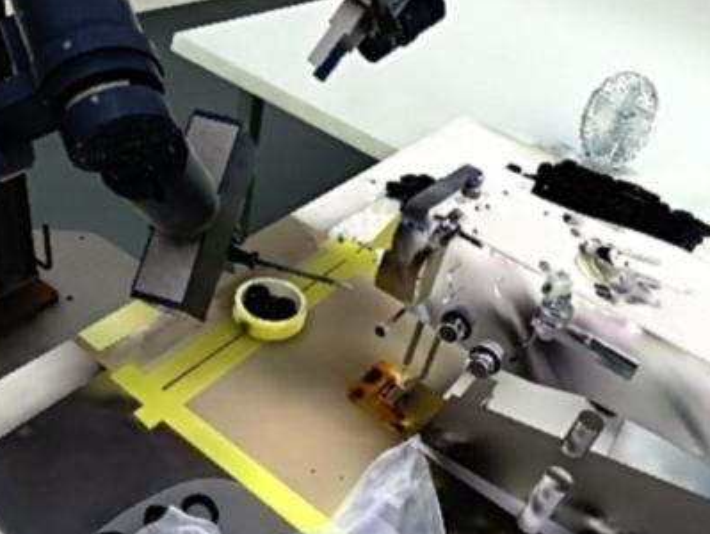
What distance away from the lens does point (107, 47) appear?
1.196 feet

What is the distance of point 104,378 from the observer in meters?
0.70

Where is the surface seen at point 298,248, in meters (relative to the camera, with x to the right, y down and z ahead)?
(-0.079, -0.025, 0.945)

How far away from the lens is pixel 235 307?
799mm

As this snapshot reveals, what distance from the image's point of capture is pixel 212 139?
54.1 centimetres

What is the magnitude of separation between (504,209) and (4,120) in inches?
15.82

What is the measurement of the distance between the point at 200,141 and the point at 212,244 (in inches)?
3.27

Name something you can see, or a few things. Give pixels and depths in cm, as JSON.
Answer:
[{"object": "small white fan", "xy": [623, 130], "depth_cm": 133.7}, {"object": "black screwdriver", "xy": [235, 253], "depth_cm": 68.4}, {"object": "dark grey mat", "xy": [22, 486], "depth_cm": 59.3}, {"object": "yellow tape roll", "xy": [285, 326], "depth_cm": 78.8}]

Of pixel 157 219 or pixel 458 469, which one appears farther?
pixel 458 469

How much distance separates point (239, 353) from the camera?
769 millimetres

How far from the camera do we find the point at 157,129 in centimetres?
38.4

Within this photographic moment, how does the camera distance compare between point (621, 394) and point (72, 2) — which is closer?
point (72, 2)

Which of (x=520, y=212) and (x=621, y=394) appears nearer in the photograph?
(x=621, y=394)

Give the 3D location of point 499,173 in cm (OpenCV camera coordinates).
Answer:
(14.6, -9.4, 68.9)

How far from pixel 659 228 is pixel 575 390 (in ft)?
2.27

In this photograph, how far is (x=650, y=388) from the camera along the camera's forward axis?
526mm

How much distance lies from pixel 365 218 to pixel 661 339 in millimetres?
588

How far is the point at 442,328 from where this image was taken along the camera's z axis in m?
0.59
